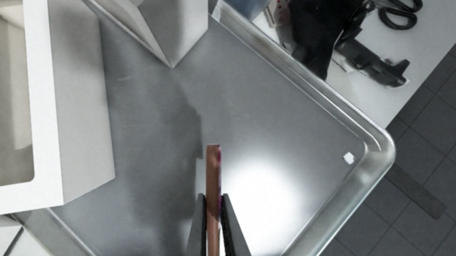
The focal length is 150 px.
Camera view: the black holder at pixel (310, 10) left or right of the gripper? Answer: That's right.
my fingertips and the scissors: how far apart? Answer: 408 mm, roughly.
tool tip to the small packet, in tool frame Answer: It needs 100 mm right, 251 mm up and 112 mm forward.
How far must you still advance to be level with the black holder? Answer: 79 mm ahead.
